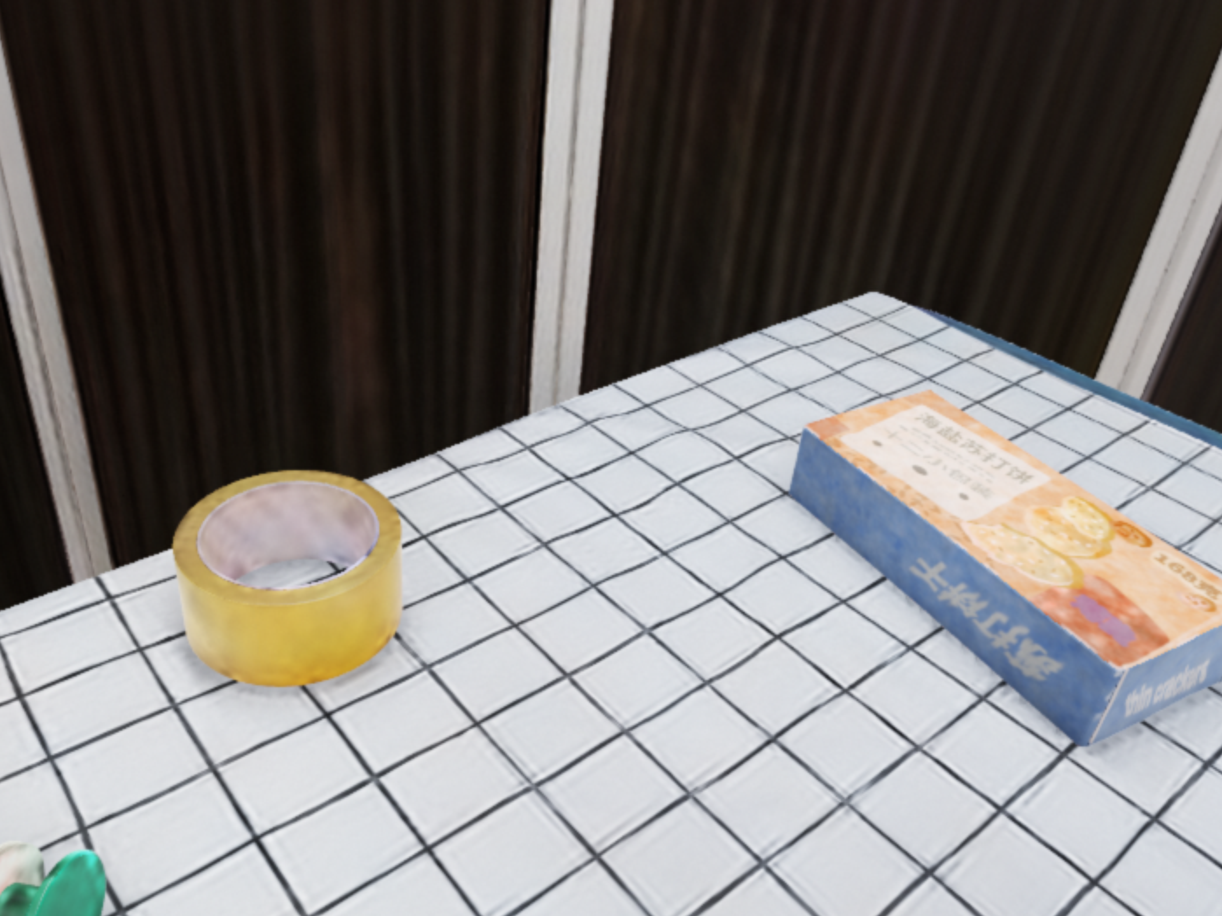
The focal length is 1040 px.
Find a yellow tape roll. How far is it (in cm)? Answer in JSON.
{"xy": [277, 502], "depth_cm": 48.8}
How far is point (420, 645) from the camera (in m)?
0.464
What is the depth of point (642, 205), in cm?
99.1
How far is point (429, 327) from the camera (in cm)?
106.8
